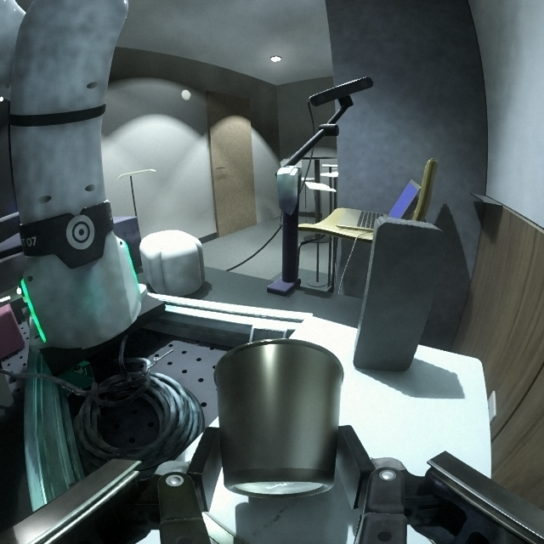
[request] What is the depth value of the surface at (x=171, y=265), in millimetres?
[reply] approx. 430 mm
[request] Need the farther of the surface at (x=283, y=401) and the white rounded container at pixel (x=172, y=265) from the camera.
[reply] the white rounded container at pixel (x=172, y=265)
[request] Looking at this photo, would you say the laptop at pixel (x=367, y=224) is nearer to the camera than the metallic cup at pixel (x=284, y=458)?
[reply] no
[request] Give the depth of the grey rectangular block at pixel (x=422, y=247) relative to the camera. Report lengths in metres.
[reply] approx. 0.164 m
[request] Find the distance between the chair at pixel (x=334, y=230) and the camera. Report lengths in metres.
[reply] approx. 0.895 m
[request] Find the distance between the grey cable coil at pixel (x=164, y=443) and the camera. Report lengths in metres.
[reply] approx. 0.172 m
